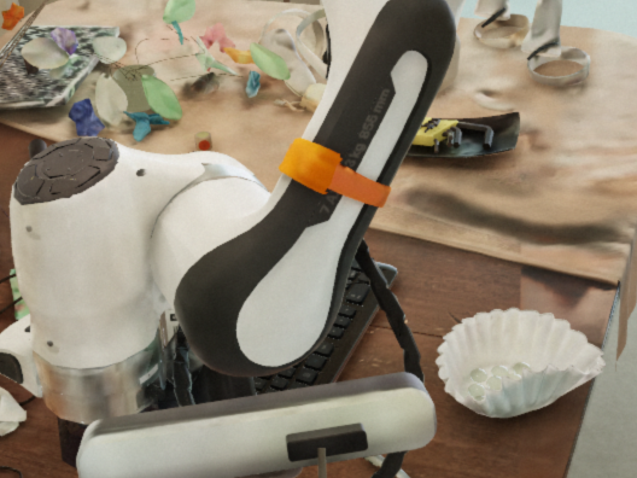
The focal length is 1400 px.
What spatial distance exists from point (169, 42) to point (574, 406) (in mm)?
1007

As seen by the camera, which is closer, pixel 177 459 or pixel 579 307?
pixel 177 459

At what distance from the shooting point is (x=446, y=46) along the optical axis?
0.841 metres

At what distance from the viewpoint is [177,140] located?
1849mm

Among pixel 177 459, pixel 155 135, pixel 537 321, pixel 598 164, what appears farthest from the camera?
pixel 155 135

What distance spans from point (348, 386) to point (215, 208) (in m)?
0.215

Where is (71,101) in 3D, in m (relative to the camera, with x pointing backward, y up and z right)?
(-1.964, 0.193, -0.347)

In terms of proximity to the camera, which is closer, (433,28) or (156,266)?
(433,28)

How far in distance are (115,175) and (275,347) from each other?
145 mm

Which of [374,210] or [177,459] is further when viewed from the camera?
[374,210]

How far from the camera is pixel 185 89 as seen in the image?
1979 mm

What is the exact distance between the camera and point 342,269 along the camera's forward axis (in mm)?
853

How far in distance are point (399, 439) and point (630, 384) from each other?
2013mm

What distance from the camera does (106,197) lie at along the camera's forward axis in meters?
0.857

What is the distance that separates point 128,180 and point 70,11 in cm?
143.9

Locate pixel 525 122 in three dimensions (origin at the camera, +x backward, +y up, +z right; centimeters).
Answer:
(-184.7, 15.2, 27.0)

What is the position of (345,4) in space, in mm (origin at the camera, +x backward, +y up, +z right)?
(-838, 140, 16)

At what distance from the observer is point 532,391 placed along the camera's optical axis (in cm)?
132.3

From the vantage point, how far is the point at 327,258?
845 millimetres

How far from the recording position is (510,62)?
78.95 inches

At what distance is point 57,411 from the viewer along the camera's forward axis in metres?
0.935

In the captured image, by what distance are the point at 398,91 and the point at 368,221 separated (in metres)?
0.082

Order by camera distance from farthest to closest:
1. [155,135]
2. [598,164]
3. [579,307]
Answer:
[155,135] → [598,164] → [579,307]
